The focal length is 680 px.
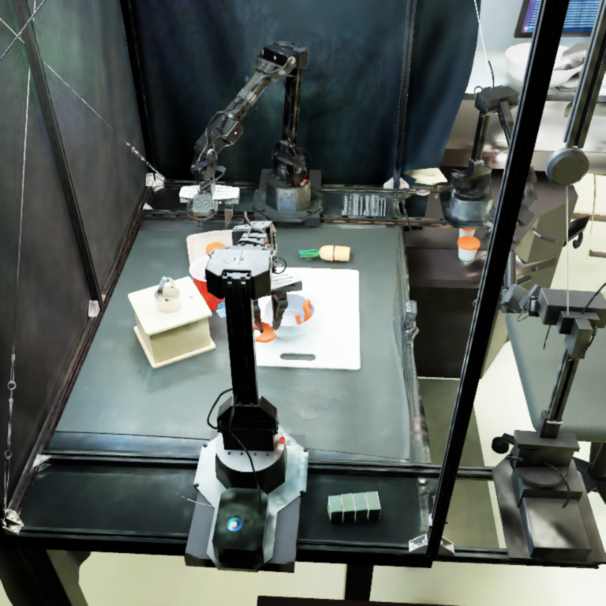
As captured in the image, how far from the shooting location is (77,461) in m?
1.31

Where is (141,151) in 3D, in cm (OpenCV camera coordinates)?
(-48.0, -45.2, 202.6)

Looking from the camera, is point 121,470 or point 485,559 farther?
point 121,470

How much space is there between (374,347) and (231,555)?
62.5cm

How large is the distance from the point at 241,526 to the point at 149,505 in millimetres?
227

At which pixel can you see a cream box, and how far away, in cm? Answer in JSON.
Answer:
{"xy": [177, 346], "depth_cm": 151.9}

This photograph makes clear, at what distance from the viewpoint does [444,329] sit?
2.38 metres

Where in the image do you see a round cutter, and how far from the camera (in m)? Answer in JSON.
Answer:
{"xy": [170, 306], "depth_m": 1.486}

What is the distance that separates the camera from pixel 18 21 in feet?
4.02

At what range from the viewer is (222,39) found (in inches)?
72.24

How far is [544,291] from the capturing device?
43.13 inches

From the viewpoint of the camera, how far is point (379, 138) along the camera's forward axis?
200.4 cm

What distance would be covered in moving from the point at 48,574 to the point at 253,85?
1171 millimetres

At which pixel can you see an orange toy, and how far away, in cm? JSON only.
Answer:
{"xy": [326, 251], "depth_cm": 180.0}

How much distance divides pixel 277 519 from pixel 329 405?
0.32m

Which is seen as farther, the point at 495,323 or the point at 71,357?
the point at 495,323

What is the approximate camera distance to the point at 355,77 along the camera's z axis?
1879mm

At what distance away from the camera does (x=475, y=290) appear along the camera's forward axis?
225.8cm

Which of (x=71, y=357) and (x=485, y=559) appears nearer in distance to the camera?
(x=485, y=559)

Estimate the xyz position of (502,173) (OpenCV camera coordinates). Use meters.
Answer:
(0.735, -0.476, 2.511)
